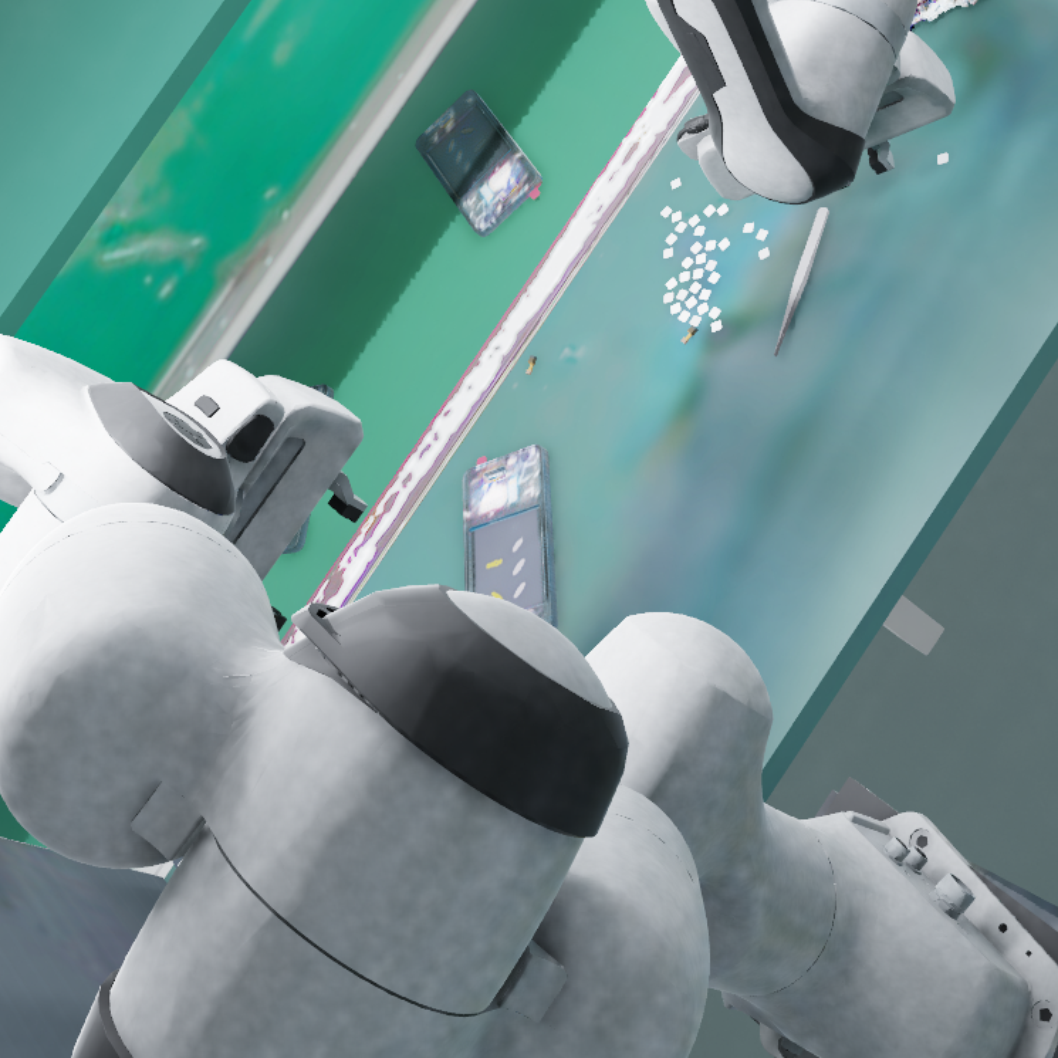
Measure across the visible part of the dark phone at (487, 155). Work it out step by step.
Actual span ~ 8.8 cm
Edge pixels: (444, 188), (511, 137)
Span in the image = sqrt((511 - 444)**2 + (188 - 137)**2) = 84 px
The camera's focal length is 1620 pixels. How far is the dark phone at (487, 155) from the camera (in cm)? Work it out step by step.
Distance from the camera = focal length * actual span / span in the image = 1620 * 8.8 / 84 = 169.7 cm
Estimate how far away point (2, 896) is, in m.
1.219
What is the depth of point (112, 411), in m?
0.851
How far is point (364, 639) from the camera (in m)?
0.511
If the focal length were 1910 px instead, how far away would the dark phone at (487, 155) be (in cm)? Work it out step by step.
Distance from the camera = focal length * actual span / span in the image = 1910 * 8.8 / 84 = 200.1 cm
